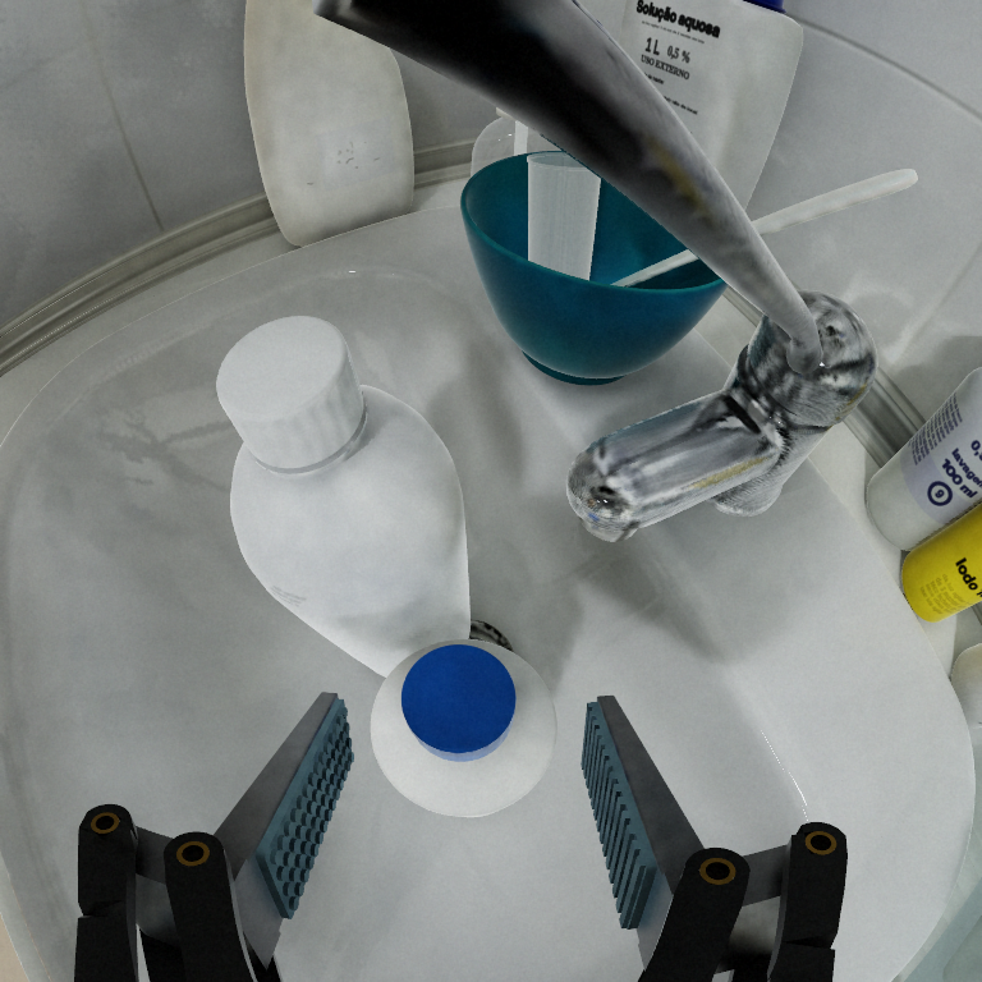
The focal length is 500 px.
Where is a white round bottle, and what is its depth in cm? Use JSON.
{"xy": [394, 526], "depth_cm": 13.4}
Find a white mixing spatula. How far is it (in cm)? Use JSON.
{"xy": [829, 200], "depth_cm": 11.7}
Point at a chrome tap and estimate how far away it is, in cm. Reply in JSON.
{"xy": [830, 368], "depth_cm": 13.2}
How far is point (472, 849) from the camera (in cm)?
24.6
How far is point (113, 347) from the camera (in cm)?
26.1
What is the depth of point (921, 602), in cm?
19.5
